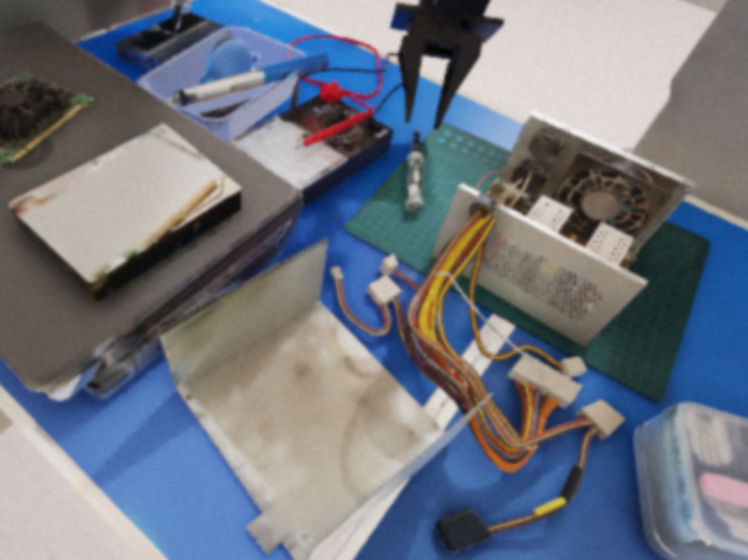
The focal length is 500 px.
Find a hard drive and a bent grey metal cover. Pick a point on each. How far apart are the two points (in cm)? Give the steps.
Hard drive: at (154, 177), depth ≈ 38.6 cm
Bent grey metal cover: at (315, 477), depth ≈ 33.0 cm
Offset across the image ≈ 24.3 cm
Depth offset = 38.6 - 33.0 = 5.6 cm
Straight-line distance = sqrt(offset across the image^2 + depth offset^2) = sqrt(24.3^2 + 5.6^2) = 24.9 cm
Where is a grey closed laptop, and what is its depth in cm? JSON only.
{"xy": [36, 330], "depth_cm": 32.7}
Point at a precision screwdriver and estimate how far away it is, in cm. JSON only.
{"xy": [415, 181], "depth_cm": 49.5}
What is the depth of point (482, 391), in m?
0.331
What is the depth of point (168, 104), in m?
0.497
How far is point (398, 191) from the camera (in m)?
0.503
